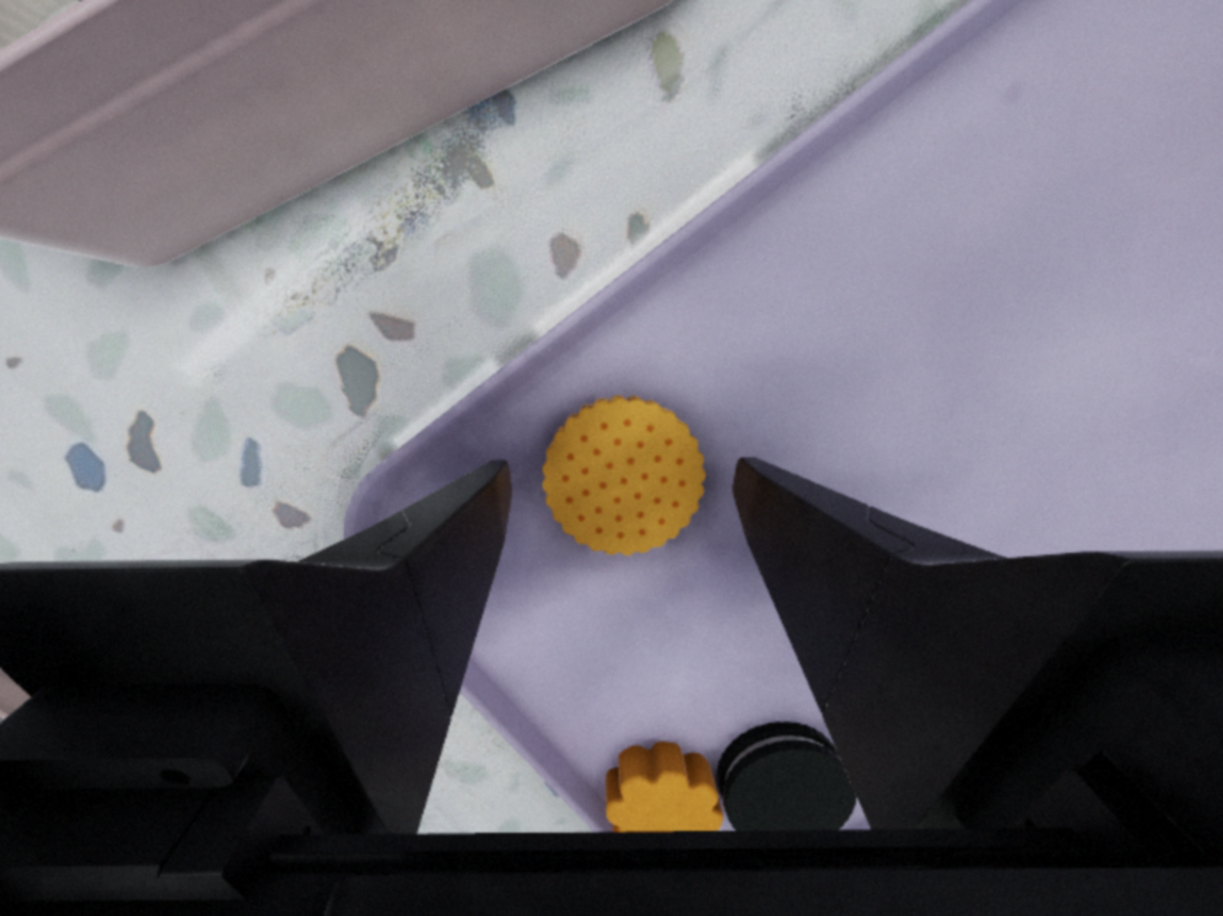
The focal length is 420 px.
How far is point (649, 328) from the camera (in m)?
0.120
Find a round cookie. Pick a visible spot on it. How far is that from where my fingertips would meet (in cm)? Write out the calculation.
Where the fingertips would meet: at (623, 477), depth: about 11.1 cm
Round cookie: at (642, 459), depth: about 11.8 cm
Forward = object depth - fingertip depth = 11.8 - 11.1 = 0.7 cm
Right of the fingertips: about 0.6 cm
Down from the fingertips: about -0.5 cm
Total distance = sqrt(forward^2 + right^2 + down^2) = sqrt(0.7^2 + 0.6^2 + (-0.5)^2) = 1.0 cm
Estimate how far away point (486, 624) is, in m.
0.145
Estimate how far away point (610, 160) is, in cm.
11.2
